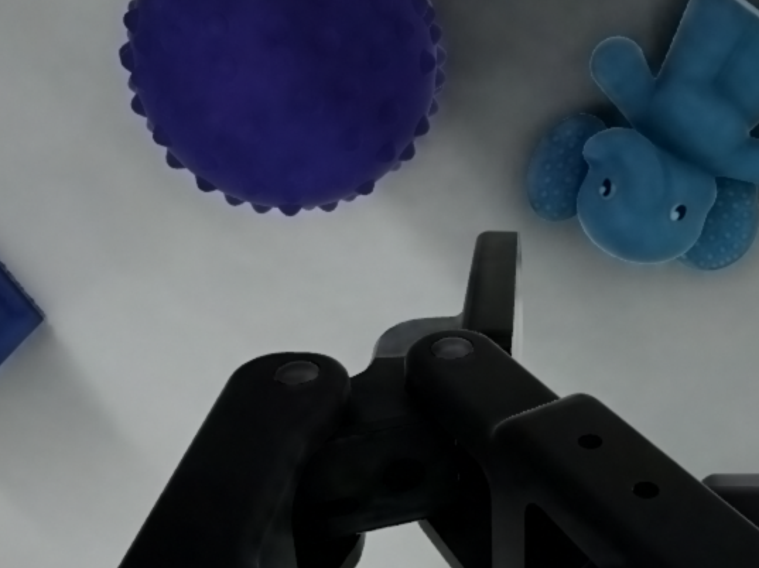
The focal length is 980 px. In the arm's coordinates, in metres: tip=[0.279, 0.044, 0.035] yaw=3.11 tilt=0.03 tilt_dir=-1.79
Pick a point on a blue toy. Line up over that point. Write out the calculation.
Blue toy: pixel (693, 110)
Where the gripper would land: (649, 81)
Error right in the picture ≈ 0.012 m
Error up in the picture ≈ -0.008 m
Picture right, in the arm's axes = (cos(yaw), sin(yaw)) = (cos(3.11), sin(3.11)) = (-1.000, 0.032)
Picture up, in the arm's axes = (-sin(yaw), cos(yaw)) = (-0.032, -1.000)
Move = error right · picture right + error up · picture up = 0.012 · (-1.000, 0.032) + (-0.008) · (-0.032, -1.000) = (-0.012, 0.008) m
New position = tip + move = (0.279, 0.044) + (-0.012, 0.008) = (0.267, 0.052) m
Length of the move = √((-0.012)² + 0.008²) = 0.014 m
Lined up already (within 0.02 m)? 0.014 < 0.02, so yes
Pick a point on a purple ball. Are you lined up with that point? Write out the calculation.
Purple ball: pixel (293, 4)
Where the gripper would land: (649, 81)
Error right in the picture ≈ -0.091 m
Error up in the picture ≈ 0.032 m
Picture right, in the arm's axes = (cos(yaw), sin(yaw)) = (cos(3.11), sin(3.11)) = (-1.000, 0.032)
Picture up, in the arm's axes = (-sin(yaw), cos(yaw)) = (-0.032, -1.000)
Move = error right · picture right + error up · picture up = -0.091 · (-1.000, 0.032) + 0.032 · (-0.032, -1.000) = (0.090, -0.035) m
New position = tip + move = (0.279, 0.044) + (0.090, -0.035) = (0.369, 0.009) m
Length of the move = √(0.090² + (-0.035)²) = 0.097 m
Lined up (within 0.02 m)? 0.097 ≥ 0.02, so no
